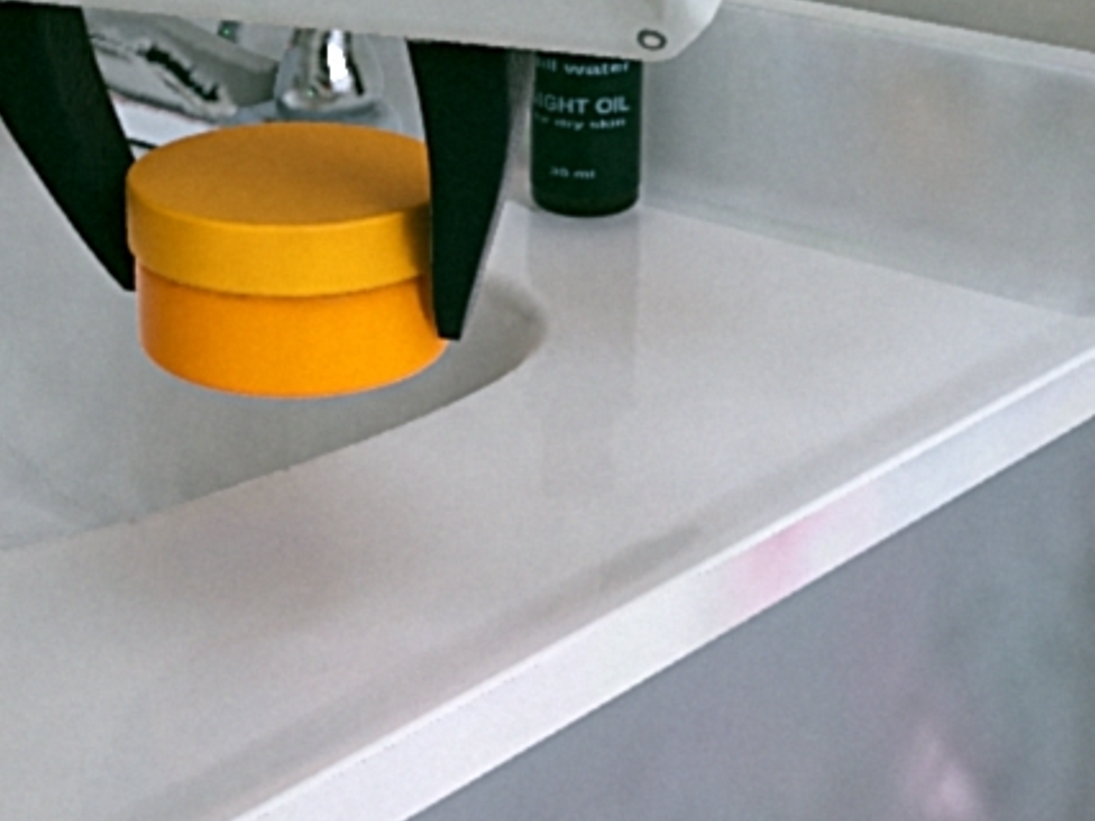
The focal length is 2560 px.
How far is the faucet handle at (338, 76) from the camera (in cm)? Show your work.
True size ≈ 3.4 cm
Edges: (279, 71), (383, 80)
Size in the image = sqrt((383 - 279)^2 + (80 - 71)^2) = 104 px
Distance from the camera = focal length * true size / size in the image = 2560 * 3.4 / 104 = 83.7 cm
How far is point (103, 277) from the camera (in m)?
0.891
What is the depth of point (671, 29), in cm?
46.1
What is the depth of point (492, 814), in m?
0.533
